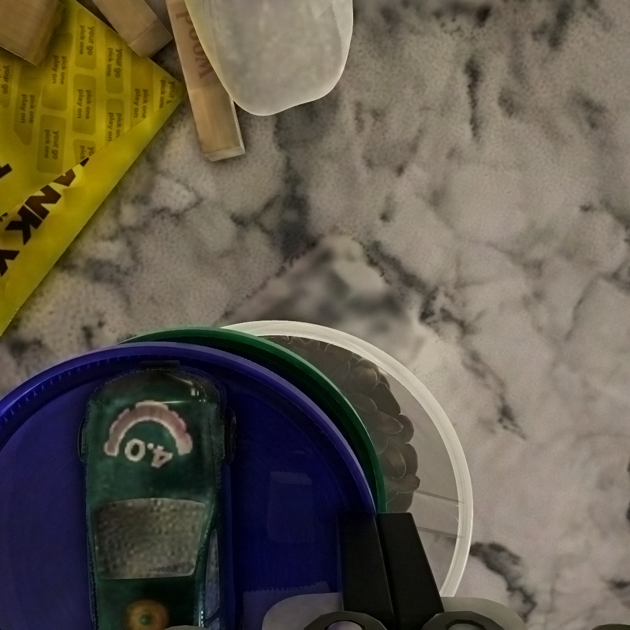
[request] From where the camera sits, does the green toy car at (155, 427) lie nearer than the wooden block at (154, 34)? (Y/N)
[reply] Y
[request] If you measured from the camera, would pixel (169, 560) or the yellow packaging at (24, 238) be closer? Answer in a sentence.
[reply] Comparing how far pixel (169, 560) and the yellow packaging at (24, 238) are from the camera, the nearer is pixel (169, 560).
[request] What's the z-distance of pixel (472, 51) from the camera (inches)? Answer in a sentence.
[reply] From where the picture was taken, pixel (472, 51) is about 10.2 inches away.
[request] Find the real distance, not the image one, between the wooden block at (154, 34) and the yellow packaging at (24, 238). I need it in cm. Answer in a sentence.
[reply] Between the wooden block at (154, 34) and the yellow packaging at (24, 238), the distance is 9.6 centimeters.
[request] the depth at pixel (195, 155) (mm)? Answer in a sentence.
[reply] In camera coordinates, pixel (195, 155) has a depth of 264 millimeters.
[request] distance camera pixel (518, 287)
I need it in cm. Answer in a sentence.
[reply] Pixel (518, 287) lies at roughly 27.1 centimeters from the camera.
